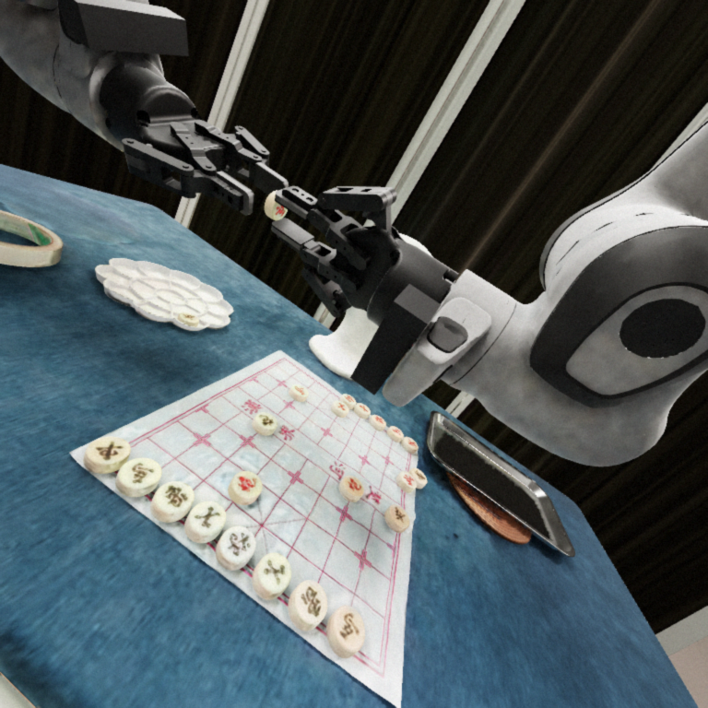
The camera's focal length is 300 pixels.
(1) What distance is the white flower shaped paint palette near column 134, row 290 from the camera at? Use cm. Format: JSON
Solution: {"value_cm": 39.0}
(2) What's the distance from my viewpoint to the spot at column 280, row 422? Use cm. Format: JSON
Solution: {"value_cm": 33.9}
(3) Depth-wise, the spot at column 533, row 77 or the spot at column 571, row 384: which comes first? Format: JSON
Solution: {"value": "spot at column 571, row 384"}
